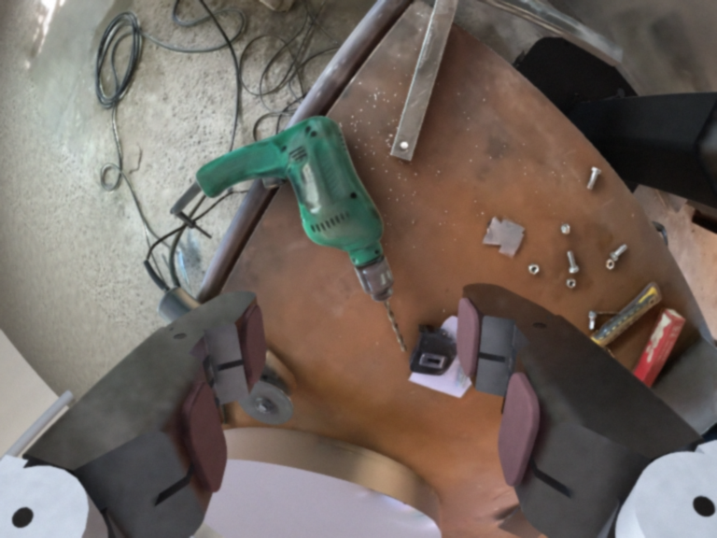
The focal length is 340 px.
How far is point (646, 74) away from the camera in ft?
2.375

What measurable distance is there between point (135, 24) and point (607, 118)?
1.733 metres

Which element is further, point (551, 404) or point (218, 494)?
point (218, 494)

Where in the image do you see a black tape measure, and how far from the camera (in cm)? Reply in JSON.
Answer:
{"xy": [442, 349], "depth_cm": 46.7}

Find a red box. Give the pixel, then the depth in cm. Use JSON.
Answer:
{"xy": [666, 332], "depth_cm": 40.5}

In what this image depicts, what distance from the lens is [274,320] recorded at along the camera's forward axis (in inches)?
20.51

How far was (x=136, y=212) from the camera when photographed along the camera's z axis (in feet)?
4.256

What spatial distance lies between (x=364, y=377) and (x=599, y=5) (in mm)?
1282

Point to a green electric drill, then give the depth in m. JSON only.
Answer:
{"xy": [319, 179], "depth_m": 0.365}

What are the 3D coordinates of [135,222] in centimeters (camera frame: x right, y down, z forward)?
(-103.4, -21.5, 131.7)

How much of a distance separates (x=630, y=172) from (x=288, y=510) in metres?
1.030

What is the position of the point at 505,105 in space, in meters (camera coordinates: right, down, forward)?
(0.186, -0.207, 0.363)

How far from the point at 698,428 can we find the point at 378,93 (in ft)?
2.497

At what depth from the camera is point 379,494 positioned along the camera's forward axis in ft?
1.755

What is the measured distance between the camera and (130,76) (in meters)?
1.056

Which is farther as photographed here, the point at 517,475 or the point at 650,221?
the point at 650,221

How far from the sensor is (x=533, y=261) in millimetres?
434

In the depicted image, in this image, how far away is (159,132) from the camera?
1.149m

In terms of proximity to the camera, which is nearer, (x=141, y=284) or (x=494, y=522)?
(x=494, y=522)

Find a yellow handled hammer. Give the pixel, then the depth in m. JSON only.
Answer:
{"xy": [606, 331], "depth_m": 0.436}

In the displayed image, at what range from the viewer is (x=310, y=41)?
3.183 ft
